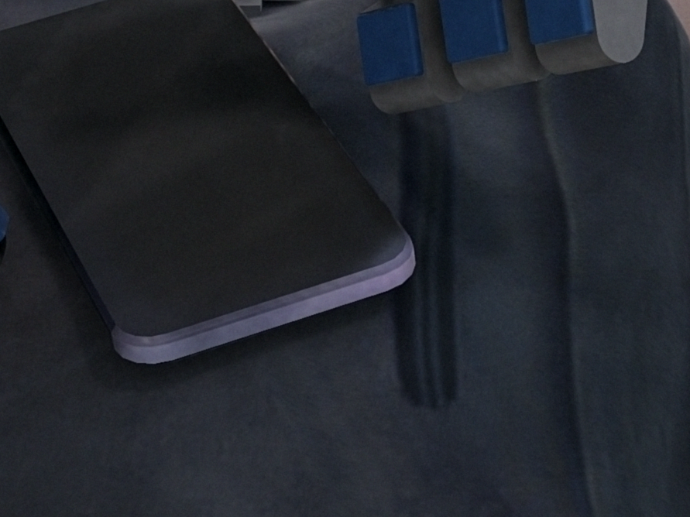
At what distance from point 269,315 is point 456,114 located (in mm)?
130

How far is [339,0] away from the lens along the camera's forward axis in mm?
846

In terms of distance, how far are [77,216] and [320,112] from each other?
81 millimetres

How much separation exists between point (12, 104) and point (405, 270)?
0.440 feet

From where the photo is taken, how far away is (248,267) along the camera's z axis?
0.687 meters

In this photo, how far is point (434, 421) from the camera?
0.674m

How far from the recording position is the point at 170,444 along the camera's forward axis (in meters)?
0.669

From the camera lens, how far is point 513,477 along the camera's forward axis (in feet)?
2.186

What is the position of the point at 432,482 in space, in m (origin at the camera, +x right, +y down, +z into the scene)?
(0.020, 0.052, 0.661)

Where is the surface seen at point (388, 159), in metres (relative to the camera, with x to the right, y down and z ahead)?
(0.011, -0.026, 0.744)

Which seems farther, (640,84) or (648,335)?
(640,84)

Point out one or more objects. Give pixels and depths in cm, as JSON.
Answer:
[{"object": "black phone", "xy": [115, 165], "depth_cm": 73.0}]

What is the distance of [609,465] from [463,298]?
5.7cm

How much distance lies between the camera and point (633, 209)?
76.7 centimetres

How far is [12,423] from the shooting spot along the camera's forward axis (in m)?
0.677

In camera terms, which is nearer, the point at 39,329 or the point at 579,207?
the point at 39,329

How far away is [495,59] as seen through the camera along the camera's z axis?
0.703 meters

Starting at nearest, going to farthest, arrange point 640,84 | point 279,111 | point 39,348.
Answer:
point 39,348, point 279,111, point 640,84
